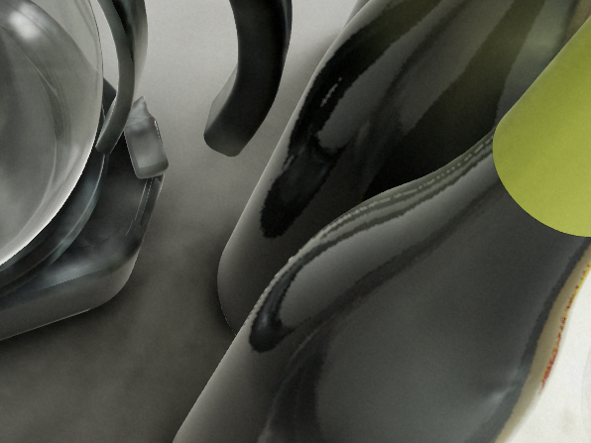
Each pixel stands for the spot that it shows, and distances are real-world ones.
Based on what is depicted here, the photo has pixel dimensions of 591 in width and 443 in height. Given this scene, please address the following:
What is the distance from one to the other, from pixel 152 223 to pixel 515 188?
10.33 inches

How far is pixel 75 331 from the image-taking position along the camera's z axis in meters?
0.439

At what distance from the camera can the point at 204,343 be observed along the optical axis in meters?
0.453

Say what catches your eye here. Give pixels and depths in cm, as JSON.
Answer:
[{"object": "wine bottle", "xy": [423, 323], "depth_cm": 26.1}]

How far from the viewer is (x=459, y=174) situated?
9.79 inches

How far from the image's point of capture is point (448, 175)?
0.254m

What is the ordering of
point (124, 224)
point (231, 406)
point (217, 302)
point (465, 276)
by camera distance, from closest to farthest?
point (465, 276), point (231, 406), point (124, 224), point (217, 302)

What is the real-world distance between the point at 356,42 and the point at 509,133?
115 millimetres

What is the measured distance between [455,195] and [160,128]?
10.53 inches

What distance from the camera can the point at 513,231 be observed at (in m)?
0.236

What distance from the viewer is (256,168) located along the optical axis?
19.69 inches

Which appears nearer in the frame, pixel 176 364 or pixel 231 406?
pixel 231 406

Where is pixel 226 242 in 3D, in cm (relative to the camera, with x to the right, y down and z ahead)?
(-2.9, 0.9, 47.8)

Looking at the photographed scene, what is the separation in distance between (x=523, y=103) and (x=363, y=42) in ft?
0.369

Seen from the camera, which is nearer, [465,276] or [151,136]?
[465,276]

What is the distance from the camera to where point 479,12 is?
0.302 meters

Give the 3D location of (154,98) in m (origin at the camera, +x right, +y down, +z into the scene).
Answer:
(-0.062, -0.054, 0.503)

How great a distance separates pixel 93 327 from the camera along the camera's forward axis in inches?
17.40
